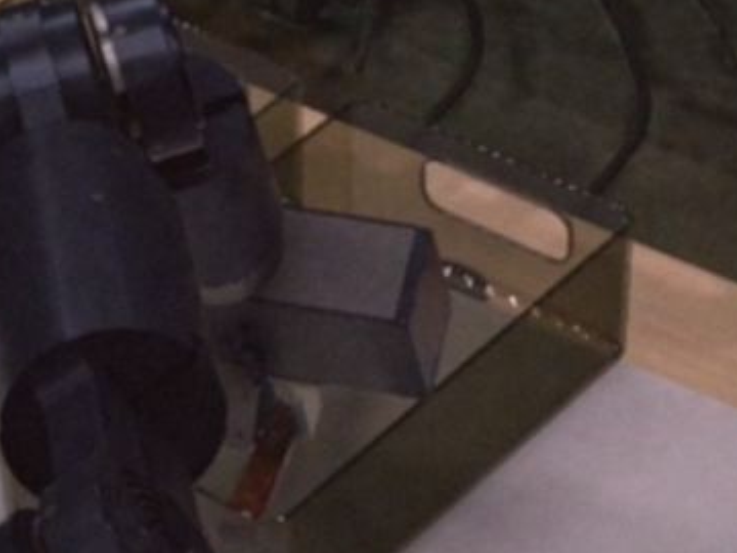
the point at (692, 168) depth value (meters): 2.89
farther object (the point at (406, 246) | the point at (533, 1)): point at (533, 1)
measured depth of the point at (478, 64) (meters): 2.99
